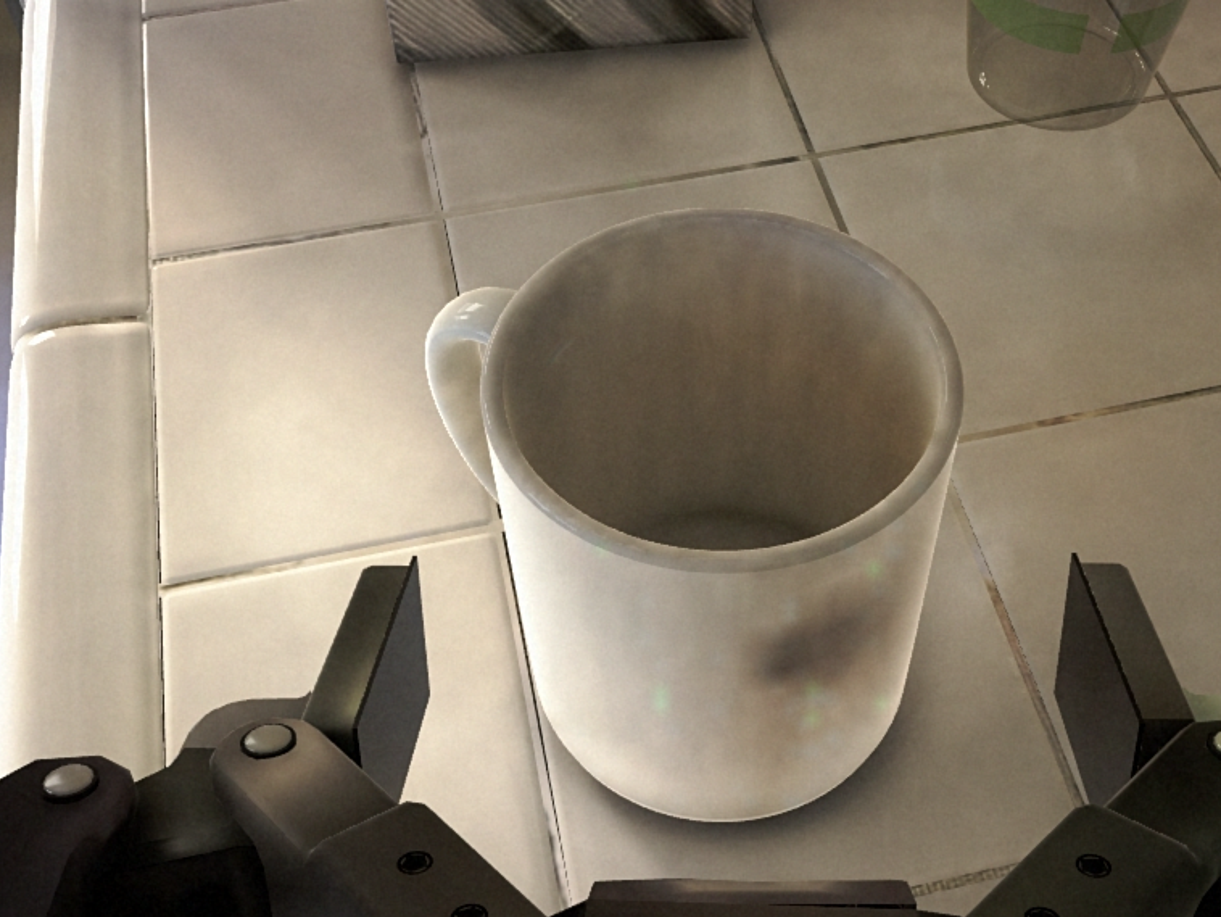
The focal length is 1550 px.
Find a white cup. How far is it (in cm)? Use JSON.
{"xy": [761, 648], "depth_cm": 26.7}
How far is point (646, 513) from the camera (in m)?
0.360
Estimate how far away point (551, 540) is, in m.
0.260
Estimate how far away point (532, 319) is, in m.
0.285
